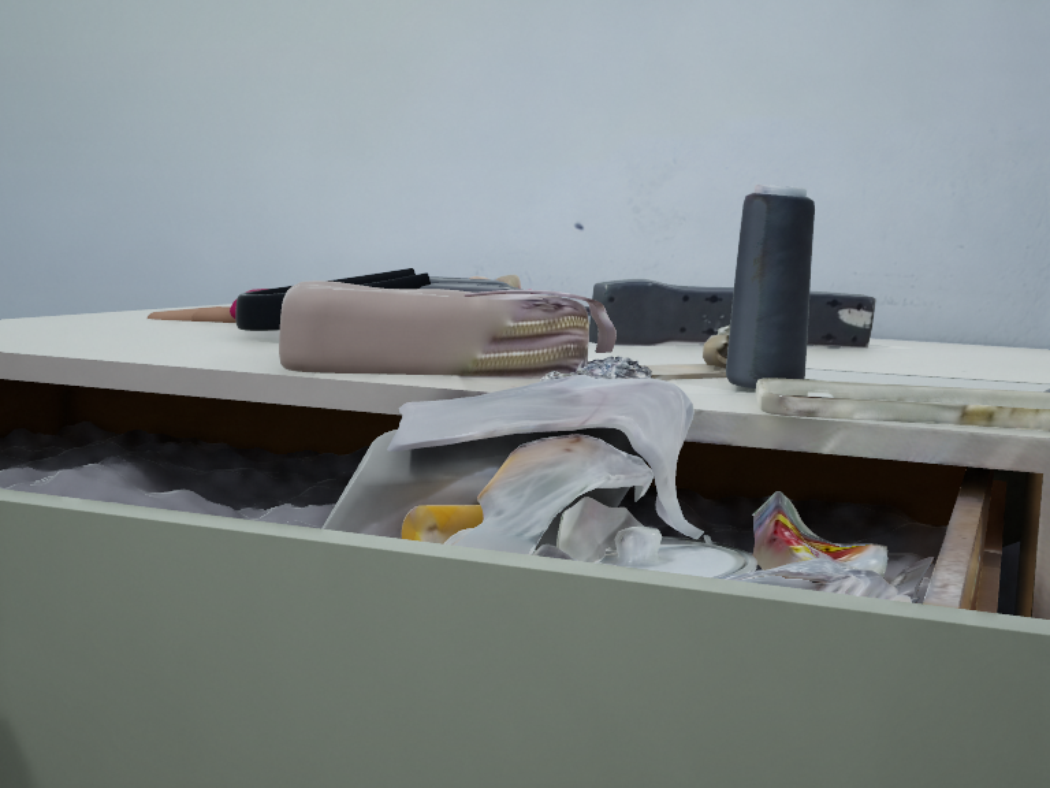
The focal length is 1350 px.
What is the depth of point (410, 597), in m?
0.431
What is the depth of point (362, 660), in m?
0.439
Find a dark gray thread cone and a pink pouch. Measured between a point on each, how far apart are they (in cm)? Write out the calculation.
Dark gray thread cone: pixel (760, 301), depth ≈ 74.2 cm
Pink pouch: pixel (417, 334), depth ≈ 77.2 cm
Offset across the image ≈ 19.2 cm
Depth offset = 77.2 - 74.2 = 3.0 cm
Straight-line distance = sqrt(offset across the image^2 + depth offset^2) = sqrt(19.2^2 + 3.0^2) = 19.4 cm
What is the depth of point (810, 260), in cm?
74.8
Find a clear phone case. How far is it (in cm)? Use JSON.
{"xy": [900, 397], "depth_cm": 71.8}
